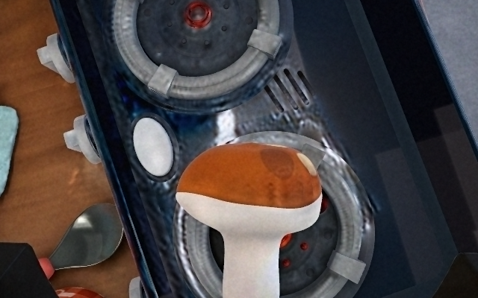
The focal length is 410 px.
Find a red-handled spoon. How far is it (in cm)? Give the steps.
Pixel: (84, 248)
Endpoints: (68, 229), (101, 262)
Apparent span = sqrt((101 - 68)^2 + (262 - 229)^2) = 47 px
Actual span ≈ 2.9 cm
Distance = focal length * actual span / apparent span = 410 * 2.9 / 47 = 25.3 cm
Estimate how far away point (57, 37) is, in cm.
21.4
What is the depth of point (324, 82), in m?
0.198
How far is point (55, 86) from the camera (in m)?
0.254
